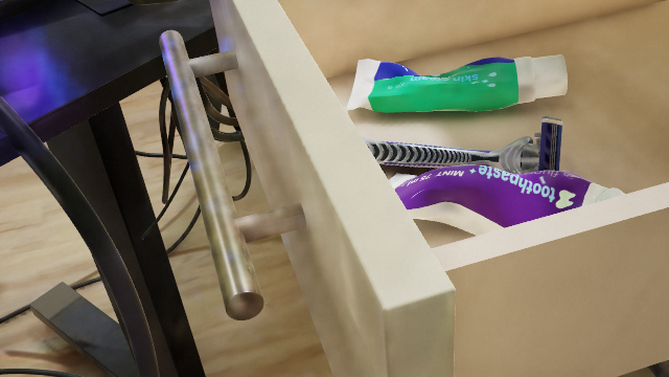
Query: Which one's nearer, pixel column 215, row 213 or the green squeeze tube seen at column 419, row 93?
Result: pixel column 215, row 213
Query: Work out how far pixel column 445, row 124 is from the green squeeze tube seen at column 419, row 93.
Result: approx. 0.022m
Query: So how far away from us is pixel column 445, row 124 in this picture?
Result: approx. 0.388m
Query: Camera-to-pixel column 71, row 156 range?
Result: approx. 0.789m
